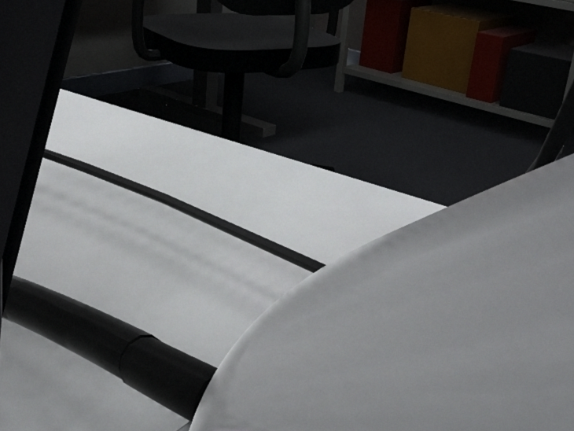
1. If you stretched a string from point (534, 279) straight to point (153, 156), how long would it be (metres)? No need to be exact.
0.43
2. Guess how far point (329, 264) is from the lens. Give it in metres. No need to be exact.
0.17
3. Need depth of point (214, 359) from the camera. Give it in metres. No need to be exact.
0.31
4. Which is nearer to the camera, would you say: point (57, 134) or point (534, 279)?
point (534, 279)
